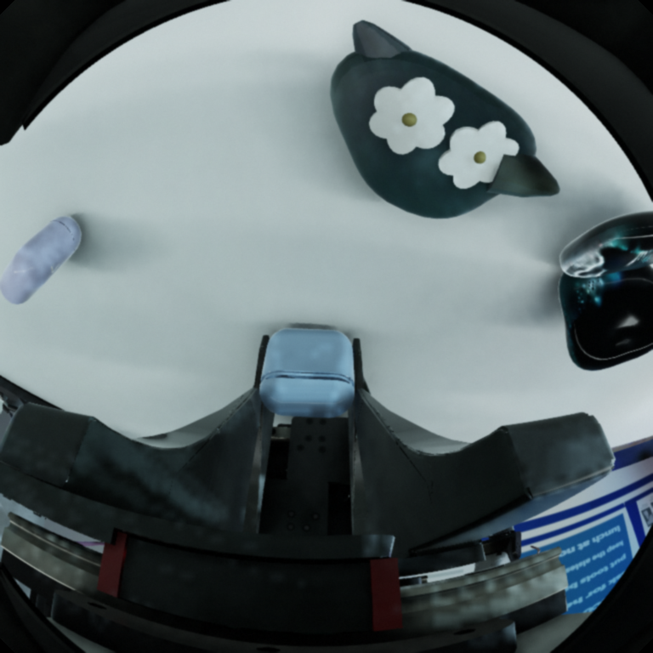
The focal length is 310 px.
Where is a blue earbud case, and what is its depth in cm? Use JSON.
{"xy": [283, 354], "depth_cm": 14.7}
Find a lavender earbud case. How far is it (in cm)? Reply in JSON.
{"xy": [34, 253], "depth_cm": 9.0}
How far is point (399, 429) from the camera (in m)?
0.087
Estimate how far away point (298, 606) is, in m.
0.021
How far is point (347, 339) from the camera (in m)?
0.160
